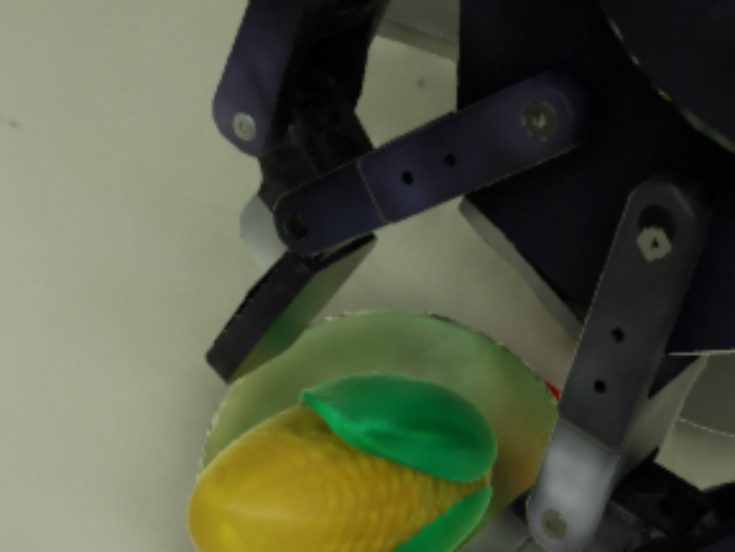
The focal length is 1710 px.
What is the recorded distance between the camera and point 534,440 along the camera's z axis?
0.378m

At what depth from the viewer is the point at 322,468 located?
336 mm

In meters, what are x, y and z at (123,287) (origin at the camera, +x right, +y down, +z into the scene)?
(-0.059, 0.003, 0.415)

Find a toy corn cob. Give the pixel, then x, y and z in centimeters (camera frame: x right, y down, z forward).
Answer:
[361, 461], at (-0.1, 3.7, 34.1)

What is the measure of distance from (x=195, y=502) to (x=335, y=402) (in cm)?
3.4

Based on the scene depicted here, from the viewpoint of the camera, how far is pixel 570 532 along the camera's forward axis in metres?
0.284

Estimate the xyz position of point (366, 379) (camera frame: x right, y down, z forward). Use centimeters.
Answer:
(0.0, 2.1, 35.4)

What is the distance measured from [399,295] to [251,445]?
0.089 metres

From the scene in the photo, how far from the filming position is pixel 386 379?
0.355 metres

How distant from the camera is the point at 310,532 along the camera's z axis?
33.2 cm

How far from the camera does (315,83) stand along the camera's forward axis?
30.5cm

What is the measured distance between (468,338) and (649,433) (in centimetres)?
9.6

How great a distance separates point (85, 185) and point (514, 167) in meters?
0.189

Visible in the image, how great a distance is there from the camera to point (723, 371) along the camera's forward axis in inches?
14.16

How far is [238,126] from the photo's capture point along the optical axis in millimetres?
295
